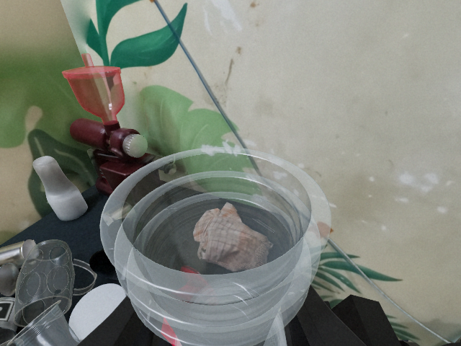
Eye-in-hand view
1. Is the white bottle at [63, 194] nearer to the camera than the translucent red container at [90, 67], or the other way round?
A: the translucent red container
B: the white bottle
A
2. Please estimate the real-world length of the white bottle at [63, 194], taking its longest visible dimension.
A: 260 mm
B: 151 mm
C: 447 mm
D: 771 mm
B
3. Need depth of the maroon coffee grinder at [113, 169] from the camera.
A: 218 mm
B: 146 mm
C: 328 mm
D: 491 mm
D
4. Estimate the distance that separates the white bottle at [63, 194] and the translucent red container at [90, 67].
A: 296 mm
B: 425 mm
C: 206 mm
A
